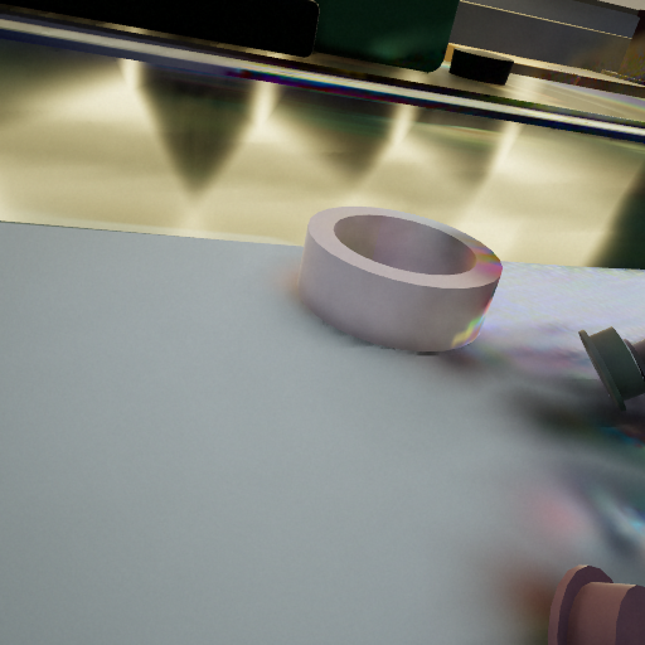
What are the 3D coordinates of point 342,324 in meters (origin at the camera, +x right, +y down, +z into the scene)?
(0.005, 0.000, 0.152)

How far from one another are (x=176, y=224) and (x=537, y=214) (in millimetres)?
200

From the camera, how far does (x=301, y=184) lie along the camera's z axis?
0.293 m

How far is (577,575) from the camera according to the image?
77 mm

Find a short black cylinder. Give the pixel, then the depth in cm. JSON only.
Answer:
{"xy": [485, 69], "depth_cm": 78.2}

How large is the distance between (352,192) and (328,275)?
156mm

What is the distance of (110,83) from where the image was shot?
16.28 inches

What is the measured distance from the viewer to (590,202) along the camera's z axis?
0.374 metres

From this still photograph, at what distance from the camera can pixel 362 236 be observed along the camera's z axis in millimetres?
183

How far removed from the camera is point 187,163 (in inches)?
11.34

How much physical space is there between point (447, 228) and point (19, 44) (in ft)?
1.473

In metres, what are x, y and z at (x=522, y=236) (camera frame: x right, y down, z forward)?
(0.095, -0.041, 0.287)

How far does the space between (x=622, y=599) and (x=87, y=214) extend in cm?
19.8

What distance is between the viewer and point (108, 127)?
0.316m

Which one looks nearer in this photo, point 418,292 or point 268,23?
point 418,292

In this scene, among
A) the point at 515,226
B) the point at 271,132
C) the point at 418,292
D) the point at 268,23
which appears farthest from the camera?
the point at 268,23

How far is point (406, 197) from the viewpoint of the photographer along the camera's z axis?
1.009ft

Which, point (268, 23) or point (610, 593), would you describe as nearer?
point (610, 593)
